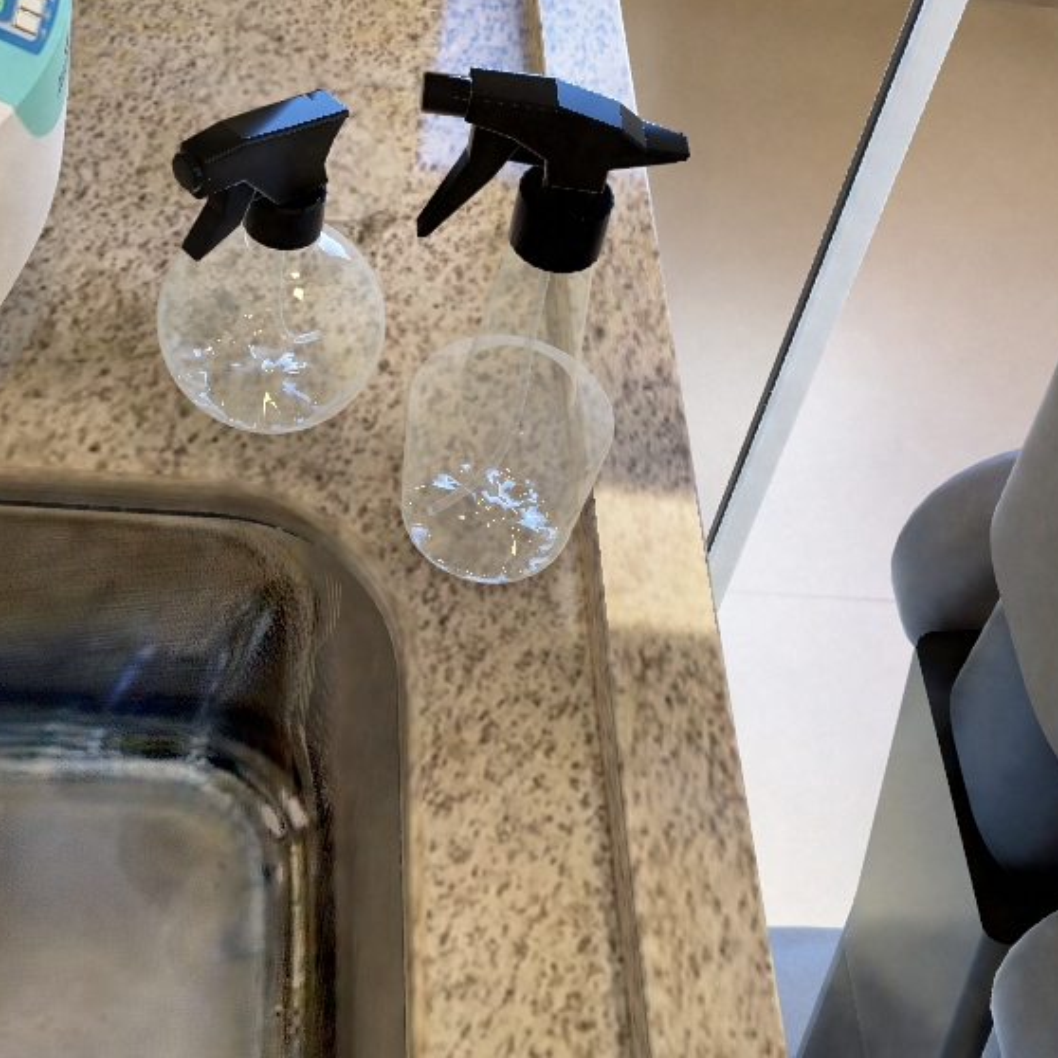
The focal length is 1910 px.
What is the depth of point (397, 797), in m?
0.756
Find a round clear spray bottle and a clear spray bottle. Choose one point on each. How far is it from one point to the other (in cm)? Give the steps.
Round clear spray bottle: pixel (236, 319), depth ~ 77.8 cm
Clear spray bottle: pixel (545, 444), depth ~ 75.2 cm
Gap in the image plane ~ 13.6 cm
Depth gap = 77.8 - 75.2 = 2.6 cm
Straight-line distance = sqrt(gap in the image plane**2 + depth gap**2) = sqrt(13.6**2 + 2.6**2) = 13.8 cm
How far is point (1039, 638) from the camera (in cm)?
70.9
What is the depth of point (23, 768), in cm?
90.7
